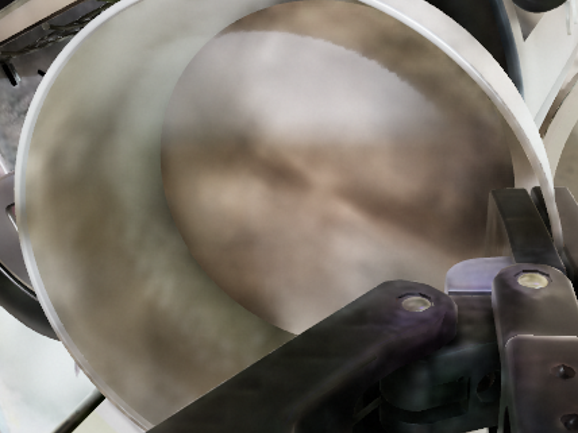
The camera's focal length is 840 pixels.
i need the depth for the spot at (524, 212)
154 millimetres
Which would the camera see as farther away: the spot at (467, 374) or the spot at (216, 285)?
The spot at (216, 285)
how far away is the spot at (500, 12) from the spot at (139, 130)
105 millimetres
